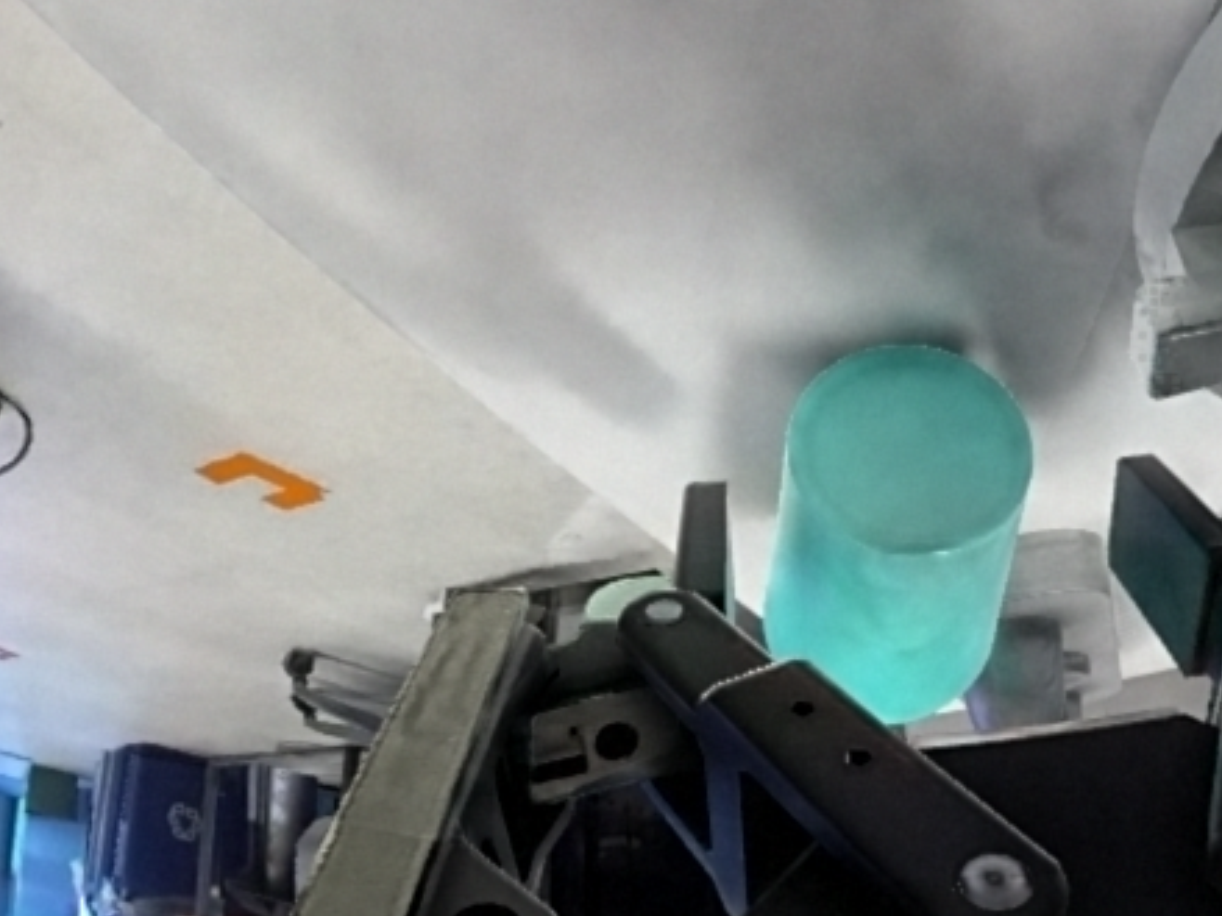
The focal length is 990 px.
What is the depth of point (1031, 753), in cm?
9.1
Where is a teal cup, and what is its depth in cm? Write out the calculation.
Position in the image: (878, 619)
Edge pixels: (779, 504), (1011, 559)
Size in pixels = √((1011 - 779)² + (559 - 504)²) = 238 px
Physical size ≈ 3.8 cm
Depth = focal length × physical size / size in pixels = 990 × 3.8 / 238 = 15.8 cm
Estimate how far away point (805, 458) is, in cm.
14.6
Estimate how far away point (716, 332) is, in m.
0.153
